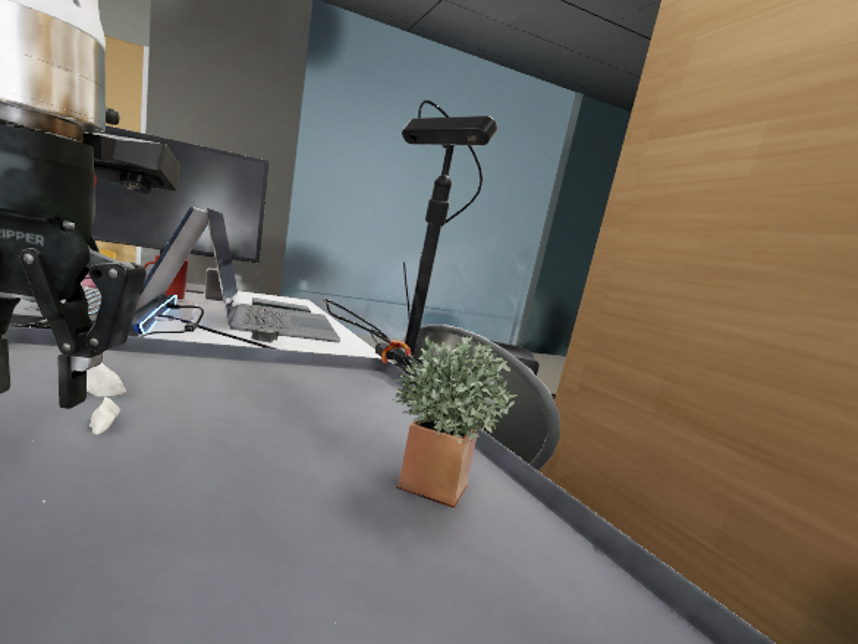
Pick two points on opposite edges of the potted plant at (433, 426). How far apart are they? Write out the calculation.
Real size ≈ 16.3 cm
Edge pixels: (399, 489), (480, 344)
Size in the image = sqrt((480 - 399)^2 + (489 - 344)^2) = 166 px
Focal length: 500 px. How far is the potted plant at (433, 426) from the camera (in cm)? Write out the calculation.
Depth = focal length * real size / size in the image = 500 * 16.3 / 166 = 49.1 cm
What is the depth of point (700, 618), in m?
0.358
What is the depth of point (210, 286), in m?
1.450
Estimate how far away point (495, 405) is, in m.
0.476
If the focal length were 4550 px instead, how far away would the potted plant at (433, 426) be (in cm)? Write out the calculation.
Depth = focal length * real size / size in the image = 4550 * 16.3 / 166 = 446.8 cm
